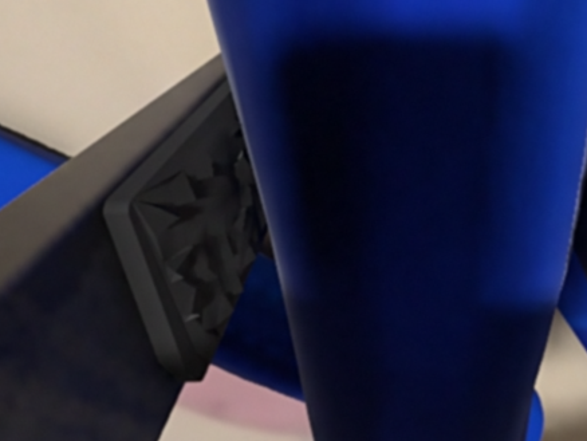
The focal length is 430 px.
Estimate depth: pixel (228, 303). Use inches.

Looks like 2.3 in.

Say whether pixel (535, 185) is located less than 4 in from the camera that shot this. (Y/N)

Y

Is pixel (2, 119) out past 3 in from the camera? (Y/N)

Y

